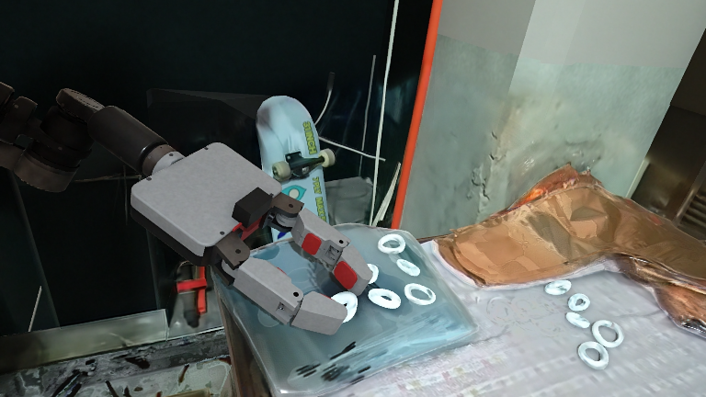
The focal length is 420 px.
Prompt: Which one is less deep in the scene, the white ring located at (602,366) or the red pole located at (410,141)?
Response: The white ring.

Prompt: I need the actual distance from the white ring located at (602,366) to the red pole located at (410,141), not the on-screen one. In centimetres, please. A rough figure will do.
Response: ~58 cm.

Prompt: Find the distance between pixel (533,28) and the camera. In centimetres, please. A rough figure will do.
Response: ~64 cm.

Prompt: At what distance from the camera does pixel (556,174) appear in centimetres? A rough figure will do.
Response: ~78 cm.

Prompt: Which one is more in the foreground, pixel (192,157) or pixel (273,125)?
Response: Pixel (192,157).

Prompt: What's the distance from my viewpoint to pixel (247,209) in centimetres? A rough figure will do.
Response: ~46 cm.

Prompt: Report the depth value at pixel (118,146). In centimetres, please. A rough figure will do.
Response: ~51 cm.

